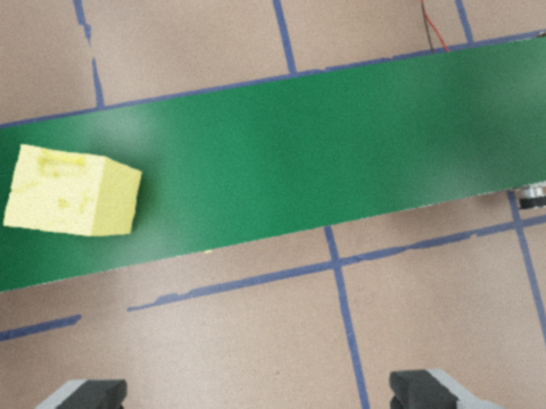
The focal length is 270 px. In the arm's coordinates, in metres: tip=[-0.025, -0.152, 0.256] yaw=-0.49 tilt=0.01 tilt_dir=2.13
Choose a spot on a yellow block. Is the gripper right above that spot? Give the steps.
Yellow block: at (82, 181)
Where the gripper would land: (262, 267)
Offset right in the picture ≈ -0.131 m
Offset up in the picture ≈ 0.083 m
Picture right, in the arm's axes = (cos(yaw), sin(yaw)) = (cos(-0.49), sin(-0.49)) = (0.882, -0.471)
Picture up, in the arm's axes = (-sin(yaw), cos(yaw)) = (0.471, 0.882)
Move = offset right × picture right + offset up × picture up = -0.131 × (0.882, -0.471) + 0.083 × (0.471, 0.882) = (-0.076, 0.135) m
Goal = tip + move = (-0.025, -0.152) + (-0.076, 0.135) = (-0.101, -0.017) m
Distance to move = √((-0.076)² + 0.135²) = 0.155 m
Lined up (within 0.02 m)? 0.155 ≥ 0.02, so no
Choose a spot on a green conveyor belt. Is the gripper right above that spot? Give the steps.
Green conveyor belt: at (436, 124)
Where the gripper would land: (262, 267)
Offset right in the picture ≈ 0.174 m
Offset up in the picture ≈ 0.152 m
Picture right, in the arm's axes = (cos(yaw), sin(yaw)) = (cos(-0.49), sin(-0.49)) = (0.882, -0.471)
Picture up, in the arm's axes = (-sin(yaw), cos(yaw)) = (0.471, 0.882)
Move = offset right × picture right + offset up × picture up = 0.174 × (0.882, -0.471) + 0.152 × (0.471, 0.882) = (0.225, 0.052) m
Goal = tip + move = (-0.025, -0.152) + (0.225, 0.052) = (0.200, -0.100) m
Distance to move = √(0.225² + 0.052²) = 0.231 m
Lined up (within 0.02 m)? 0.231 ≥ 0.02, so no
